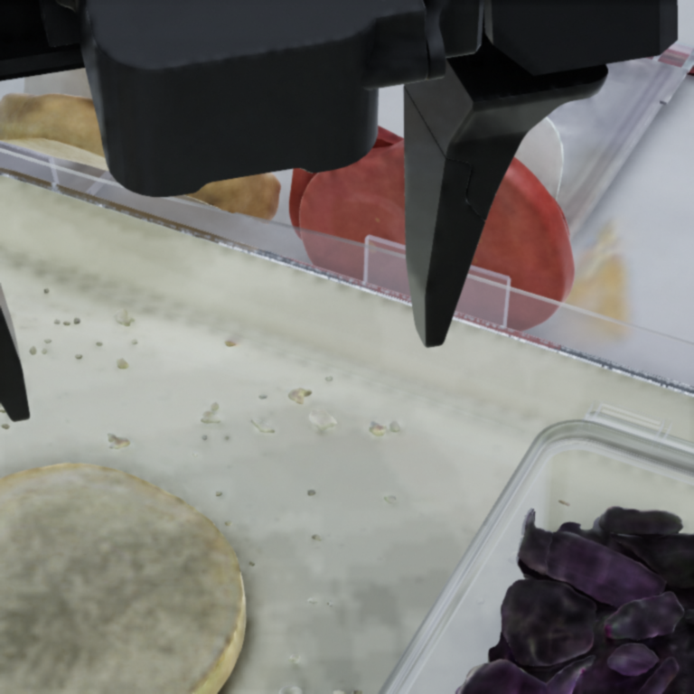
i need the depth for the spot at <614, 2>
Reply in plain English. -> The spot at <614, 2> sits 18.3 inches from the camera.
Which one is closer up, the purple cabbage shred located at <599, 563> or the spot at <371, 233>? Reply in plain English. -> In the comparison between the purple cabbage shred located at <599, 563> and the spot at <371, 233>, the closer to the camera is the purple cabbage shred located at <599, 563>.
The spot at <344, 79> from the purple cabbage shred located at <599, 563>, distance? Reply in plain English. -> The distance of the spot at <344, 79> from the purple cabbage shred located at <599, 563> is about 8.6 inches.
Pick the nearer of the spot at <344, 79> and the spot at <258, 451>. Reply in plain English. -> In the comparison between the spot at <344, 79> and the spot at <258, 451>, the closer to the camera is the spot at <344, 79>.
How far away does the spot at <341, 359> sit from the point where this was shot? Reply in plain English. -> Along the camera's viewing axis, the spot at <341, 359> is 26.9 inches out.
Where along the depth axis is the spot at <353, 106>, counting from the camera? Reply in plain English. -> The photo places the spot at <353, 106> at a depth of 16.1 inches.
Estimate the distance between the camera and the spot at <73, 193>. Reply in plain English. -> From the lens, the spot at <73, 193> is about 27.7 inches away.
